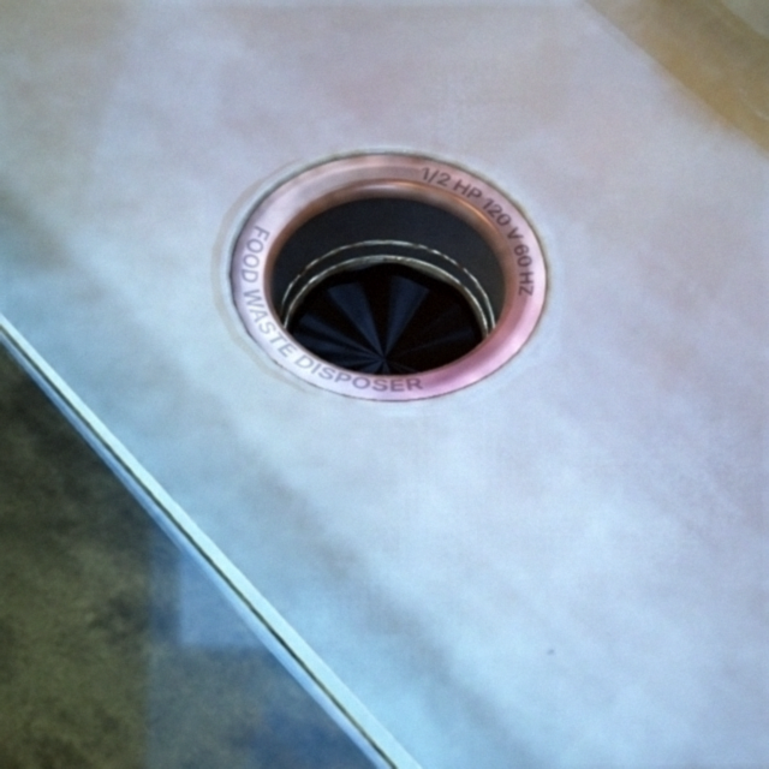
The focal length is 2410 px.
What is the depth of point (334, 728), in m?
0.51
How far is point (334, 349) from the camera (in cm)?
91.3
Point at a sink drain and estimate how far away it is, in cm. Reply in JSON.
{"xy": [452, 237], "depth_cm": 91.2}
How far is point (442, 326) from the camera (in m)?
0.92
